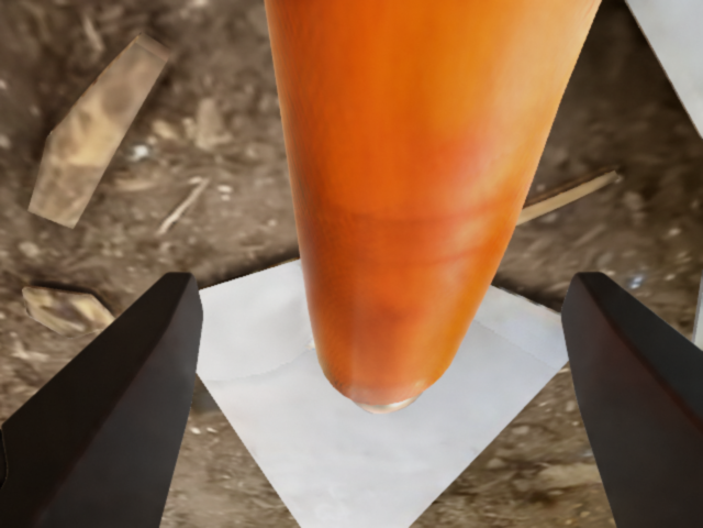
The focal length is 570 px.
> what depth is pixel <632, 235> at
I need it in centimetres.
15.1 centimetres
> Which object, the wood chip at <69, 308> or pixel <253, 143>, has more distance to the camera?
the wood chip at <69, 308>
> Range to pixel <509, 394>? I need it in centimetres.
18.7 centimetres
